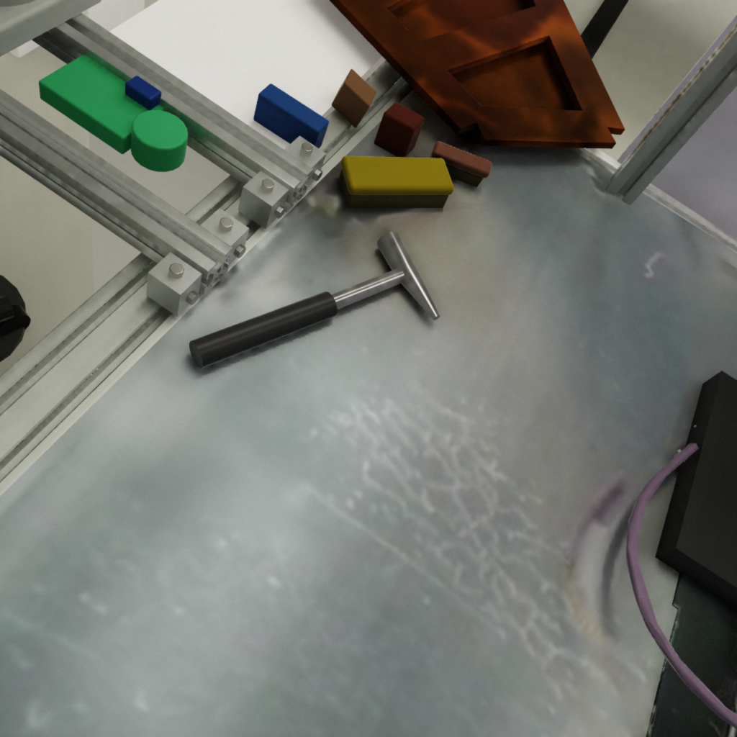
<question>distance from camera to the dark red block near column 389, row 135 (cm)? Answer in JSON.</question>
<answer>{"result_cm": 64.8}</answer>
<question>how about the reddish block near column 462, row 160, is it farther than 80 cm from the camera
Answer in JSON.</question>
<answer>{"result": false}</answer>
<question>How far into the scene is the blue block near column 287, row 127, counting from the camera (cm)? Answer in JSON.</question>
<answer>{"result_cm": 60.6}</answer>
